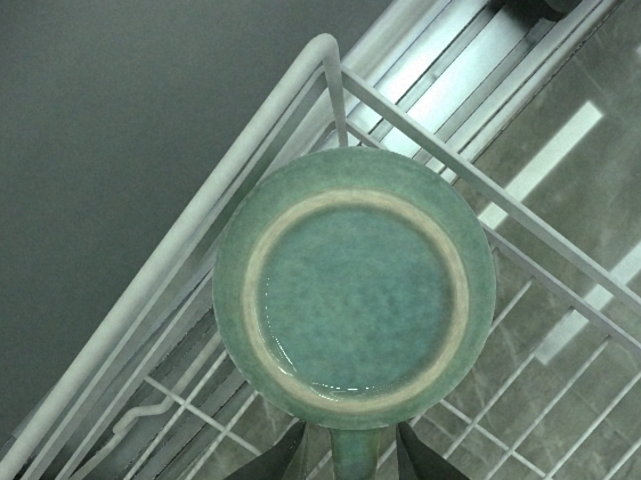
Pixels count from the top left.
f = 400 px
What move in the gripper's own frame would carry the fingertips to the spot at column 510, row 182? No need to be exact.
10 centimetres to the right, 14 centimetres up, 6 centimetres forward.
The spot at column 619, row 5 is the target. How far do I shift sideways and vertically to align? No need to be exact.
16 centimetres to the right, 25 centimetres up.
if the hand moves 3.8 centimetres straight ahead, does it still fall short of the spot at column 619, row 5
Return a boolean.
True
